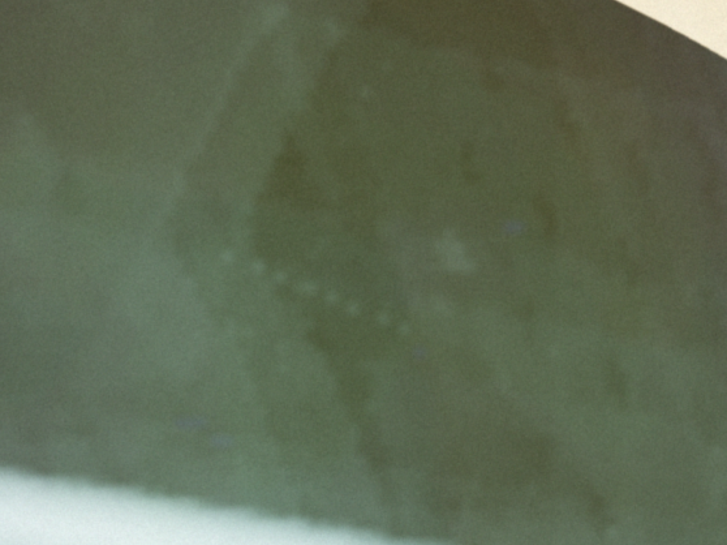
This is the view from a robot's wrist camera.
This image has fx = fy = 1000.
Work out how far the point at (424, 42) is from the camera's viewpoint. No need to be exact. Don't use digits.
Thirty centimetres
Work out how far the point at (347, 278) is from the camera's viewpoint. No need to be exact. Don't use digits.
Twenty-five centimetres
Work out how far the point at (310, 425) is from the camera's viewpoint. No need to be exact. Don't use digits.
Twenty-two centimetres
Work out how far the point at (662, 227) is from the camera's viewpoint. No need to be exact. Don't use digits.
Twenty-eight centimetres
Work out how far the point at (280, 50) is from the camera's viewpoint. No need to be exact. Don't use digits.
Twenty-nine centimetres
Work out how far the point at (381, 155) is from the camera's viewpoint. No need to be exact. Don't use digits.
Twenty-seven centimetres
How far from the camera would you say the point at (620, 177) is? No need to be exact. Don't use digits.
Twenty-nine centimetres
